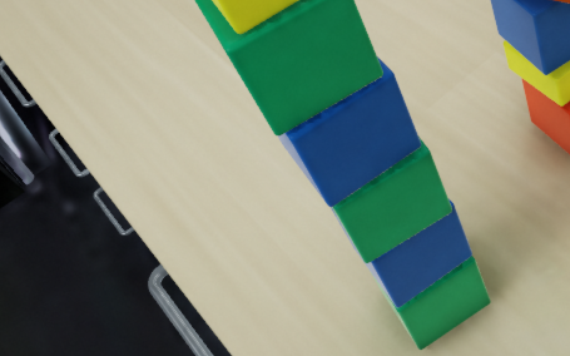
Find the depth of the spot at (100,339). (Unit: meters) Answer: 1.48
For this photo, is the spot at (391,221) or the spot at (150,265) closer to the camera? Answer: spot at (391,221)
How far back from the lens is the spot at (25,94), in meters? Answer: 1.98
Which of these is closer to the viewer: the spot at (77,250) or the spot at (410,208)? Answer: spot at (410,208)
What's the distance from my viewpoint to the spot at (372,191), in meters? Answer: 0.22
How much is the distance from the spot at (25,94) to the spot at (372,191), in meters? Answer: 1.87
